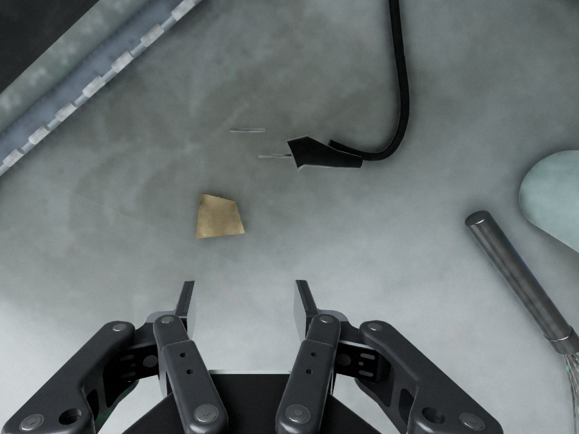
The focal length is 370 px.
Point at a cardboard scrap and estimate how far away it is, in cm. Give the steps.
Location: (214, 211)
Edges: (215, 196), (220, 236)
Size in the image = sqrt((220 - 215)^2 + (236 - 196)^2) = 40 px
Physical size ≈ 3.0 cm
Distance = focal length * physical size / size in the image = 370 * 3.0 / 40 = 27.8 cm
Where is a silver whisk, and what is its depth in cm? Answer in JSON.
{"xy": [527, 293], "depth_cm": 26.3}
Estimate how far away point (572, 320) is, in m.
0.296
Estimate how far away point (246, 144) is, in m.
0.253
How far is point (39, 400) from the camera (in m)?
0.112
